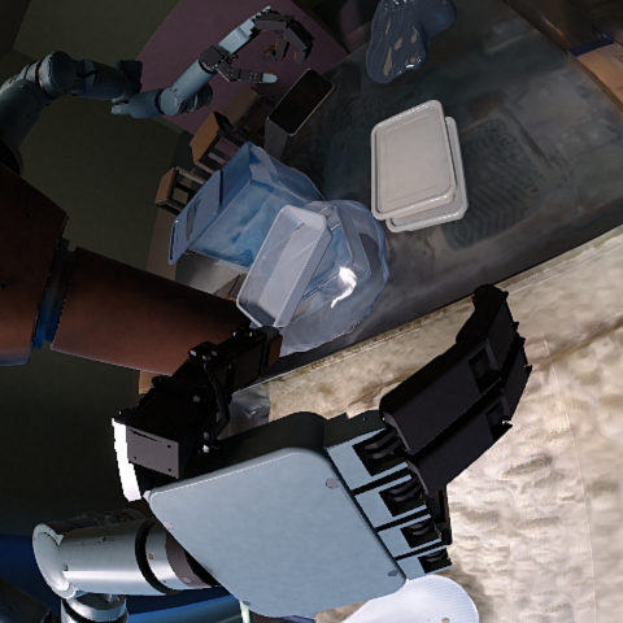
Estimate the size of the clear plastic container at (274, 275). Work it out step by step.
Actual span ≈ 15.2 cm
Edges: (256, 324), (312, 211)
Apparent span = √((312 − 256)² + (324 − 211)²) = 126 px
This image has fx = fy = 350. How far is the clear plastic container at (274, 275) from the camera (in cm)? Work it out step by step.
Depth = focal length × actual span ÷ apparent span = 350 × 15.2 ÷ 126 = 42.2 cm
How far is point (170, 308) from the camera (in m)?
0.472
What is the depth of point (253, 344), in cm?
19.7
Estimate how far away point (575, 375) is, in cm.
21.3
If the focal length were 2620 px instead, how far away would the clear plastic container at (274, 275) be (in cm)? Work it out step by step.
Depth = focal length × actual span ÷ apparent span = 2620 × 15.2 ÷ 126 = 316.1 cm
